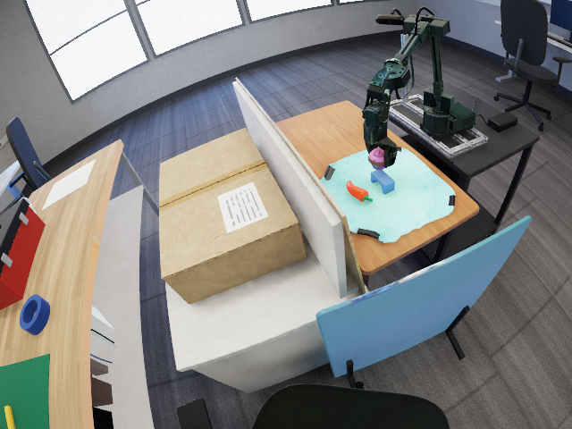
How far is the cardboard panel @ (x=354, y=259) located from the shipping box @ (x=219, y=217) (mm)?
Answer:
336
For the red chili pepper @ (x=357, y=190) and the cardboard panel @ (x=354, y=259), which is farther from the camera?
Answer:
red chili pepper
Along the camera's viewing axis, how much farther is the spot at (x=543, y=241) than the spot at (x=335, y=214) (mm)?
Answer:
658
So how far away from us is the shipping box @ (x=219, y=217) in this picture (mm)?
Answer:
659
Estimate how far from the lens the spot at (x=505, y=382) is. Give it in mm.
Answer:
747
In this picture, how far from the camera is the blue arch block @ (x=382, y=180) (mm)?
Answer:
623
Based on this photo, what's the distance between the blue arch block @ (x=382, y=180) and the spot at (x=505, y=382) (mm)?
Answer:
1012
